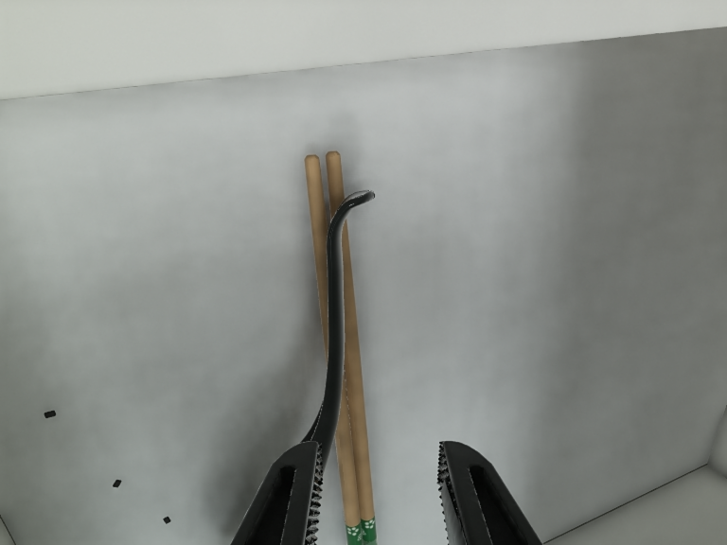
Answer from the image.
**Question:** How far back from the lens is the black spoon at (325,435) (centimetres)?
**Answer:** 17.1 cm.

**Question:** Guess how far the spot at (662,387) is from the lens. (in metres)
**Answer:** 0.299 m.

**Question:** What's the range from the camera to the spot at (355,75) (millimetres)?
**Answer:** 158 mm.

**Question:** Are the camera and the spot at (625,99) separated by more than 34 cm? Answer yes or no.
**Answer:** No.

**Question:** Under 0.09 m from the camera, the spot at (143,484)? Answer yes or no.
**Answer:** No.

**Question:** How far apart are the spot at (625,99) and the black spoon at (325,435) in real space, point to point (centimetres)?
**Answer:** 16.7 cm.

